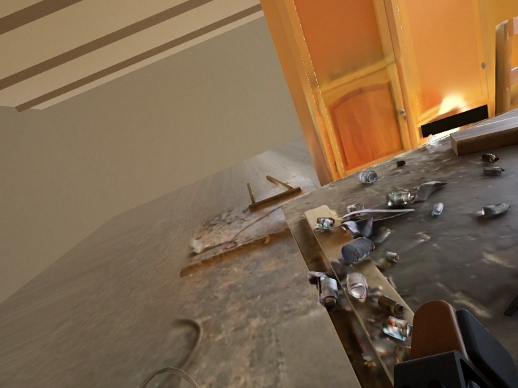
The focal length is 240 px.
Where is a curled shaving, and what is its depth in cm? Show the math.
Pixel: (328, 288)
Edge pixels: (318, 292), (337, 291)
Size in the image = √((337 − 318)² + (292 − 291)²) = 19 px
Real size ≈ 2.1 cm
Depth = focal length × real size / size in the image = 240 × 2.1 / 19 = 26.5 cm
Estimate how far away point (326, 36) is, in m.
1.317
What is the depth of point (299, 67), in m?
1.341
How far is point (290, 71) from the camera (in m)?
1.511
